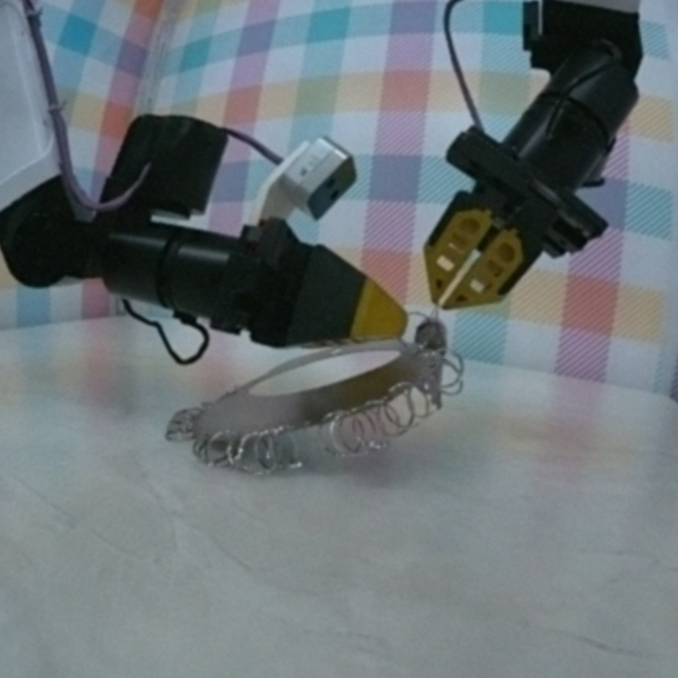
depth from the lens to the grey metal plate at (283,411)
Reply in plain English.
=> The grey metal plate at (283,411) sits 23.8 cm from the camera.
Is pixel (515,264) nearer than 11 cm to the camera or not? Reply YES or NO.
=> NO
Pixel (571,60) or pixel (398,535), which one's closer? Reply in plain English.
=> Measured from the camera, the closer of pixel (398,535) and pixel (571,60) is pixel (398,535).
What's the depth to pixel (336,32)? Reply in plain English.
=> The range from the camera to pixel (336,32) is 73.6 cm.
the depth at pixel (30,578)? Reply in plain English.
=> Seen from the camera, pixel (30,578) lies at a depth of 10.9 cm.
